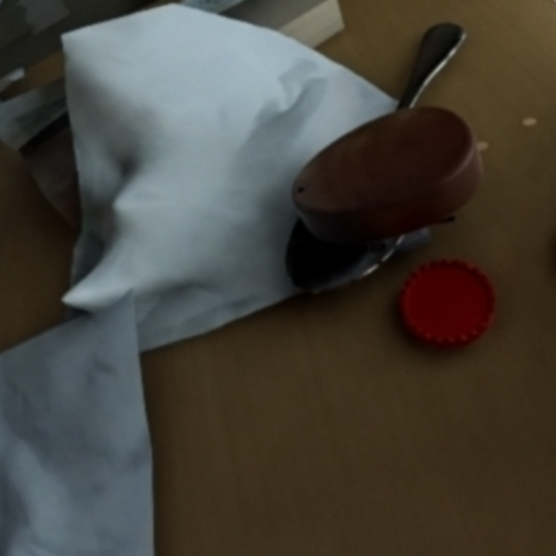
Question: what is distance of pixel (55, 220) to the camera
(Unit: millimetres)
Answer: Around 272 mm.

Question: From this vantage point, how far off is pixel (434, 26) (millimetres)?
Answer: Around 259 mm.

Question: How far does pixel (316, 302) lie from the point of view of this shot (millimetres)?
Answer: Around 187 mm.

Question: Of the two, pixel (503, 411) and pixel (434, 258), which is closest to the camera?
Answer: Pixel (503, 411).

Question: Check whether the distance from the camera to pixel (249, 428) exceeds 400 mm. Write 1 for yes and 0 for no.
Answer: 0

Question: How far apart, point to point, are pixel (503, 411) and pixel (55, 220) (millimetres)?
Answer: Around 246 mm.

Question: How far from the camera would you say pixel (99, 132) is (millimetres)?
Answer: Around 209 mm.

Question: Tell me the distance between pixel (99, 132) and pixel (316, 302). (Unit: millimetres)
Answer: Around 120 mm.

